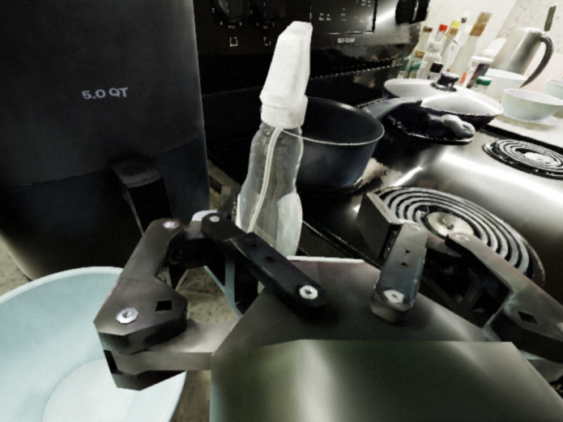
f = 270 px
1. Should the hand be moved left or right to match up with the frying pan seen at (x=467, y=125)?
right
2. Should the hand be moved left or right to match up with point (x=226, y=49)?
left
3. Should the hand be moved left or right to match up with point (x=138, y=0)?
left
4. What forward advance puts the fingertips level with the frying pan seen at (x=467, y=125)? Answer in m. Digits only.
0.305
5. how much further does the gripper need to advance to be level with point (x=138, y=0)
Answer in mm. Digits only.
111
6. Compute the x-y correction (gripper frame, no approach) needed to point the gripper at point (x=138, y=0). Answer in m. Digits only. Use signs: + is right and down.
[-0.114, -0.115]
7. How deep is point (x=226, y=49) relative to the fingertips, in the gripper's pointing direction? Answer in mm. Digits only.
345
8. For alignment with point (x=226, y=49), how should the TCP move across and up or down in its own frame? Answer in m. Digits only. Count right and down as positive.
[-0.066, -0.092]
